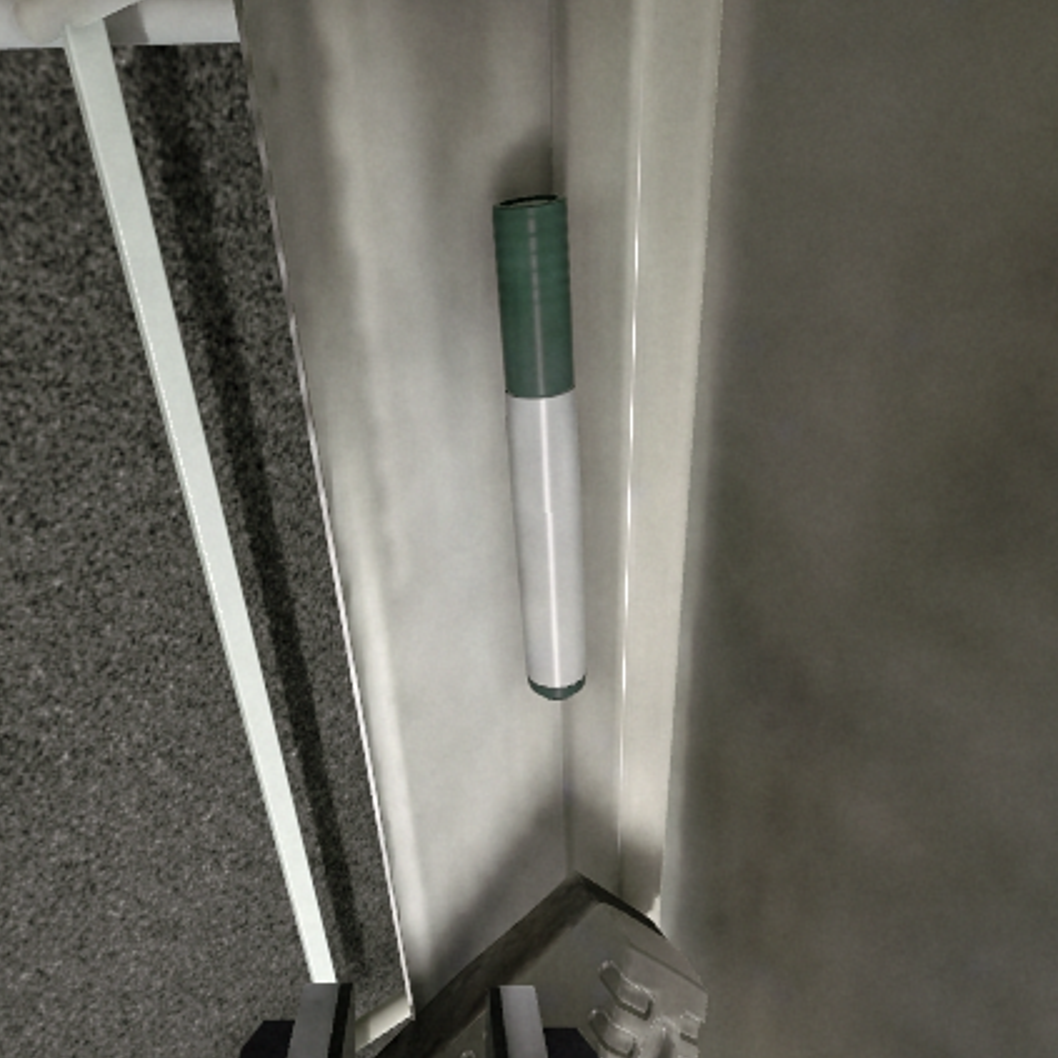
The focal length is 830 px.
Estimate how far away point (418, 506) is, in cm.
20.9
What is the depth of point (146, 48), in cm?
70.1
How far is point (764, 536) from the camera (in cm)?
56.1
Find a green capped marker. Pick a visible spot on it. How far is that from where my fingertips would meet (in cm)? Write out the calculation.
Where the fingertips would meet: at (422, 1038), depth ~ 11.5 cm
Green capped marker: at (549, 468), depth ~ 20.7 cm
Forward = object depth - fingertip depth = 20.7 - 11.5 = 9.2 cm
Right of the fingertips ~ 3.0 cm
Down from the fingertips ~ -9.1 cm
Straight-line distance = sqrt(forward**2 + right**2 + down**2) = sqrt(9.2**2 + 3.0**2 + (-9.1)**2) = 13.3 cm
